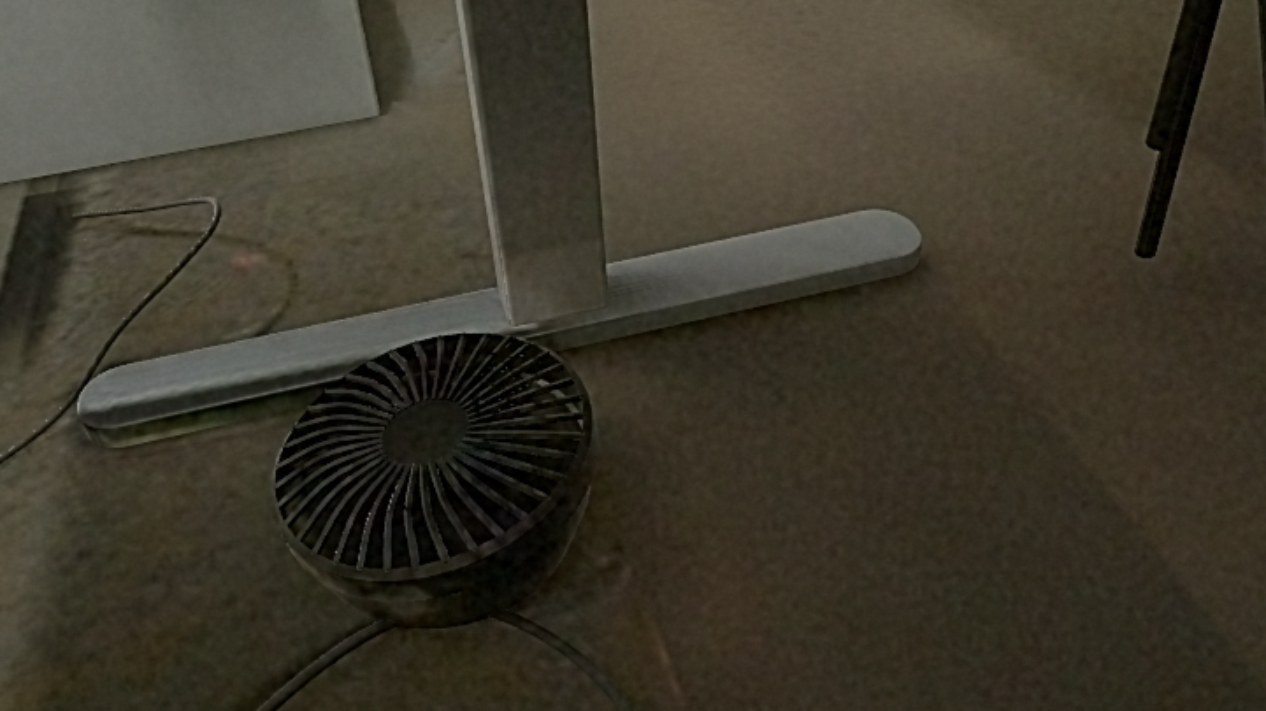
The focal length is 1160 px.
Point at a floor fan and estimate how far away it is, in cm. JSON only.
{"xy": [367, 483], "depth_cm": 69.6}
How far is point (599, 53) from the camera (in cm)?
130.8
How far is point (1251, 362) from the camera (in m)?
0.861
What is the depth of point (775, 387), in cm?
86.4
